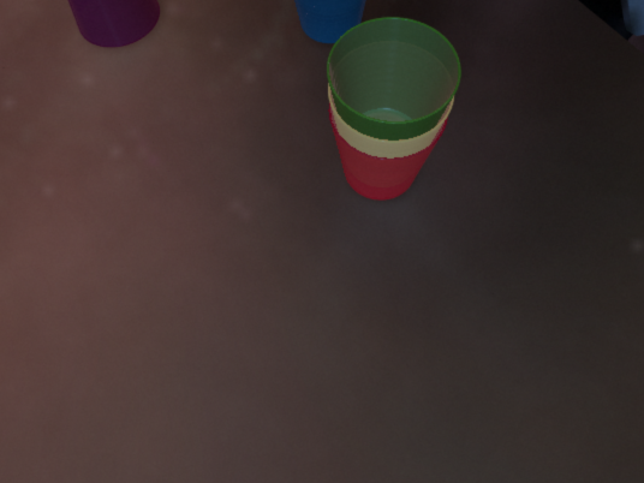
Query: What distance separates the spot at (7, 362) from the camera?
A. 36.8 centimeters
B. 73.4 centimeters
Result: A. 36.8 centimeters
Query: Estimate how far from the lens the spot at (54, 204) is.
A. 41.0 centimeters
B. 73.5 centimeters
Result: A. 41.0 centimeters
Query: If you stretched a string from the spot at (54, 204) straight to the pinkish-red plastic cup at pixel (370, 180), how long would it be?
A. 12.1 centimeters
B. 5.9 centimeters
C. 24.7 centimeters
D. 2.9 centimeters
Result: C. 24.7 centimeters
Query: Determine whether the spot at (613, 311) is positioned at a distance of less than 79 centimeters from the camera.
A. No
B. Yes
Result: B. Yes
